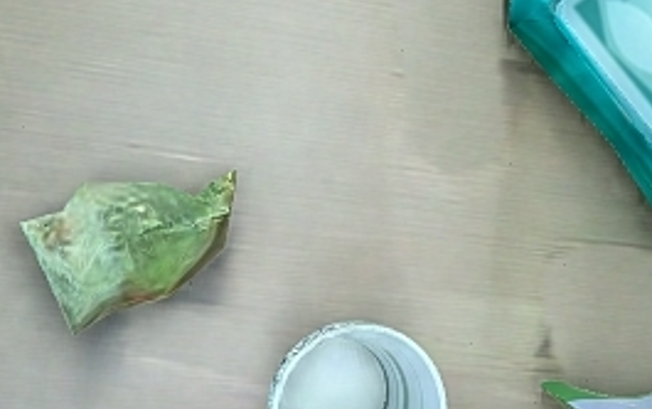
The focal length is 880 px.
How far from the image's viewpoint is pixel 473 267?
48.8cm

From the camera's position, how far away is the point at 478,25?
498mm

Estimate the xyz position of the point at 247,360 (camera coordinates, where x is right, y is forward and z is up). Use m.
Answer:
(-0.039, 0.468, -0.079)

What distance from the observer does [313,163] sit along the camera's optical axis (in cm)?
48.0

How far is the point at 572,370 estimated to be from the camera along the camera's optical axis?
491 millimetres

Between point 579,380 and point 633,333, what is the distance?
4.2 cm

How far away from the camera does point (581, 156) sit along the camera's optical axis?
50.1 cm

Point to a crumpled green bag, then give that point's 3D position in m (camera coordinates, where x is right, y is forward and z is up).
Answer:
(77,252), at (-0.112, 0.420, -0.021)

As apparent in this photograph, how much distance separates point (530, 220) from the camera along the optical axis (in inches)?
19.44

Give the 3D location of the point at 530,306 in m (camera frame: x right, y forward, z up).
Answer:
(0.115, 0.490, -0.057)

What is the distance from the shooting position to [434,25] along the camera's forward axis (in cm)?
49.5

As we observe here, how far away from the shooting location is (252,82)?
47.9 centimetres

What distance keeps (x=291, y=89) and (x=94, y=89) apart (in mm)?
102
